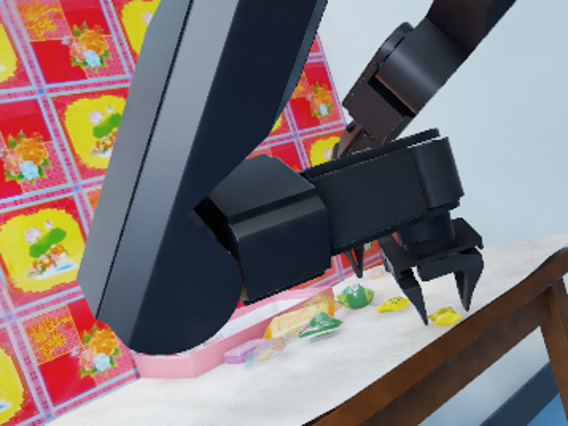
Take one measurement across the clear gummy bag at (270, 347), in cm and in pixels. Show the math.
Physical span ≈ 6.4 cm
Edge pixels: (245, 361), (287, 339)
Apparent span = √((287 - 245)² + (361 - 339)²) = 47 px
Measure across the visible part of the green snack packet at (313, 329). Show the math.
Physical span ≈ 5.3 cm
Edge pixels: (299, 338), (333, 318)
Apparent span = √((333 - 299)² + (338 - 318)²) = 39 px
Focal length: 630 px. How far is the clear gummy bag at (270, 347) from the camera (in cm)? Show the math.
Depth = focal length · physical span / apparent span = 630 · 6.4 / 47 = 85.8 cm
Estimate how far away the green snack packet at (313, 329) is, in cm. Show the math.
Depth = focal length · physical span / apparent span = 630 · 5.3 / 39 = 85.6 cm
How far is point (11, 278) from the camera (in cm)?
87.0
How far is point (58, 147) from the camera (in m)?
0.936
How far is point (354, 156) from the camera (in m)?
0.539
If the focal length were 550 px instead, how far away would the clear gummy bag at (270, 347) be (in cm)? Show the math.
Depth = focal length · physical span / apparent span = 550 · 6.4 / 47 = 74.9 cm
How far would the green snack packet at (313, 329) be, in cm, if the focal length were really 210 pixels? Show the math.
Depth = focal length · physical span / apparent span = 210 · 5.3 / 39 = 28.5 cm
